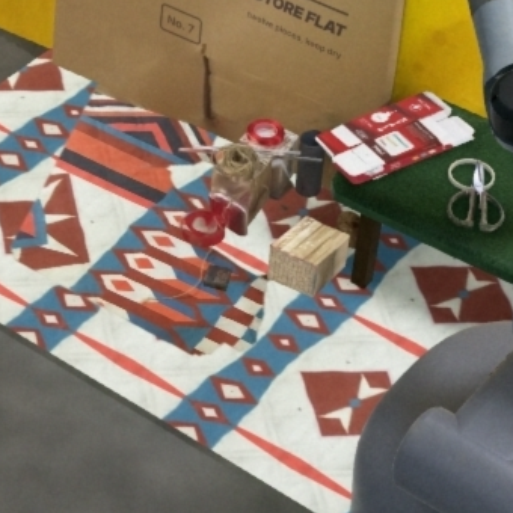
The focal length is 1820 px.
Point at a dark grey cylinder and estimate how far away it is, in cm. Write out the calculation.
Position in the image: (304, 174)
Opposite edges: (307, 197), (314, 129)
Apparent span = √((314 − 307)² + (197 − 129)²) = 68 px
Physical span ≈ 14.6 cm
Distance = focal length × physical span ÷ apparent span = 1820 × 14.6 ÷ 68 = 390.8 cm
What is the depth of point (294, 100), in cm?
378.5
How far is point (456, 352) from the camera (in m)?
3.123
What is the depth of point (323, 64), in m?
3.689
